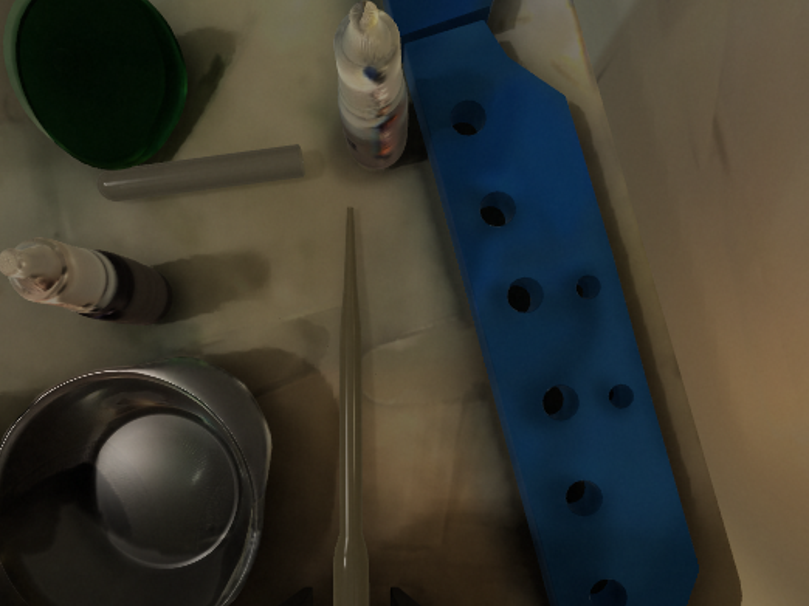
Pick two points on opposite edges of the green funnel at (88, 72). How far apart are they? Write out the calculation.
Actual span ≈ 5.4 cm
Edges: (36, 125), (154, 7)
Span in the image = √((154 - 36)² + (125 - 7)²) = 167 px
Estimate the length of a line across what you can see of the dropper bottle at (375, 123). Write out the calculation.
Actual span ≈ 2.1 cm
Edges: (342, 125), (407, 122)
Span in the image = √((407 - 342)² + (125 - 122)²) = 65 px
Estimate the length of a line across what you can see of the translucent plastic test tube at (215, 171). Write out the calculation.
Actual span ≈ 7.5 cm
Edges: (97, 187), (303, 160)
Span in the image = √((303 - 97)² + (187 - 160)²) = 208 px
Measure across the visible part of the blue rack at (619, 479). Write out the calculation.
Actual span ≈ 4.8 cm
Edges: (483, 361), (630, 321)
Span in the image = √((630 - 483)² + (361 - 321)²) = 152 px
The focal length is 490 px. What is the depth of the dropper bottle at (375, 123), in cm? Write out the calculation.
Distance = focal length · actual span / span in the image = 490 · 2.1 / 65 = 15.8 cm
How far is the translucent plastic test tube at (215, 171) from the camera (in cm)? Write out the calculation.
Distance = focal length · actual span / span in the image = 490 · 7.5 / 208 = 17.7 cm
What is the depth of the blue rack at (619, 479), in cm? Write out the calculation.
Distance = focal length · actual span / span in the image = 490 · 4.8 / 152 = 15.5 cm
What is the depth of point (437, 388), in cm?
17.9
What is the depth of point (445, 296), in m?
0.178
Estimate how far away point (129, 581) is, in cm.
17.9
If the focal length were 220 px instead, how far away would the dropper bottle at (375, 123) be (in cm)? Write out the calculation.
Distance = focal length · actual span / span in the image = 220 · 2.1 / 65 = 7.1 cm
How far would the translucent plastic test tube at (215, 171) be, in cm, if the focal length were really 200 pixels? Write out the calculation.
Distance = focal length · actual span / span in the image = 200 · 7.5 / 208 = 7.2 cm
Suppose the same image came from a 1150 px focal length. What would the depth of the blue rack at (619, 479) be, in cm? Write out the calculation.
Distance = focal length · actual span / span in the image = 1150 · 4.8 / 152 = 36.3 cm
